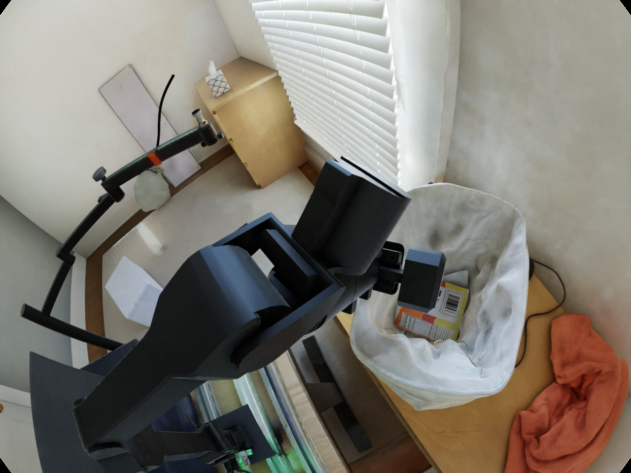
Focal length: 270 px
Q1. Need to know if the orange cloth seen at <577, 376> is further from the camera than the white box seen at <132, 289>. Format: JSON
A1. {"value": false}

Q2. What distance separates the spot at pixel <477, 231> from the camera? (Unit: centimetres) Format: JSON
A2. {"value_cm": 37.3}

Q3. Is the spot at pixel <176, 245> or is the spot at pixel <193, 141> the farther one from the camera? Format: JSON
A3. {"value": "spot at pixel <176, 245>"}

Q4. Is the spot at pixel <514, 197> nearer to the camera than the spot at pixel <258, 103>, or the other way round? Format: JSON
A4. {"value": "spot at pixel <514, 197>"}

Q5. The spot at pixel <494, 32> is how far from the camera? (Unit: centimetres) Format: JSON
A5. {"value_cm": 30.1}

